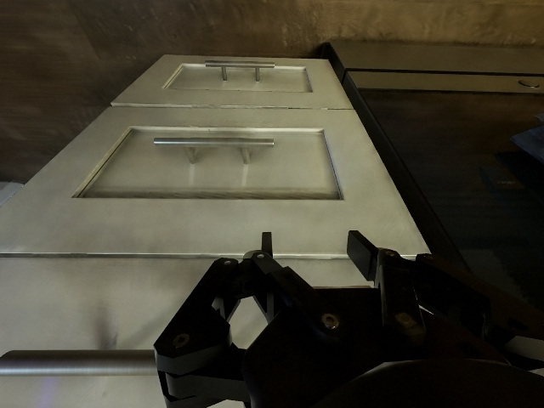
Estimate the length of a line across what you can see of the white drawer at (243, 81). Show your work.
Physical size ≈ 44.7 cm
Edges: (136, 80), (339, 83)
Apparent size = √((339 - 136)² + (83 - 80)²) = 203 px
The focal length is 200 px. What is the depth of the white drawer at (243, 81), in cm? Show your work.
Distance from the camera = focal length × physical size / apparent size = 200 × 44.7 / 203 = 44.0 cm
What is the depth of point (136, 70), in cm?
67.8
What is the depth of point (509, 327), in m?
0.069
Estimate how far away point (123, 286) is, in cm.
17.0
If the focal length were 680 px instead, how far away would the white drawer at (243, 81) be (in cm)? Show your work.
Distance from the camera = focal length × physical size / apparent size = 680 × 44.7 / 203 = 149.7 cm
